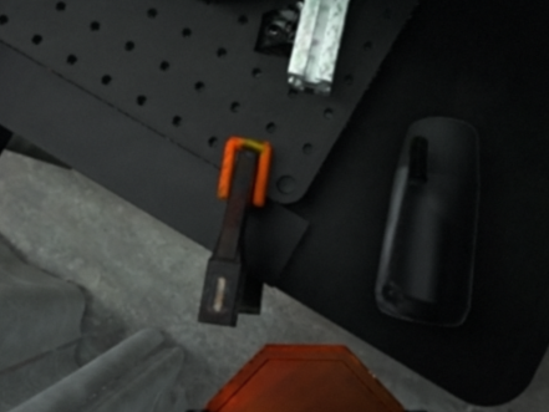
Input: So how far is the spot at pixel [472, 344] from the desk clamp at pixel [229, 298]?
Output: 15.4 cm
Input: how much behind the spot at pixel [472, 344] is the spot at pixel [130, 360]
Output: 60.6 cm
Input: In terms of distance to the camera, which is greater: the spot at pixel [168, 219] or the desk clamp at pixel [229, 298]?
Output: the spot at pixel [168, 219]
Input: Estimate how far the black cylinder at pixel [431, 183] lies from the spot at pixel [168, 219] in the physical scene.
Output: 15.8 cm
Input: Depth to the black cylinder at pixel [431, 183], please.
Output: 23.0 cm
